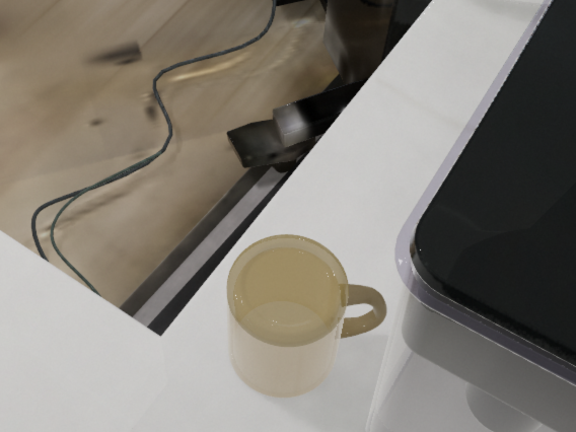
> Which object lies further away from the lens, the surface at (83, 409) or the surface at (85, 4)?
the surface at (85, 4)
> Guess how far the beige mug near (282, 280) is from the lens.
21.1 inches
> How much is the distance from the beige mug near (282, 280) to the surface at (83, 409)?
6.2 inches
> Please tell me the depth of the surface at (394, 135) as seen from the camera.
27.7 inches
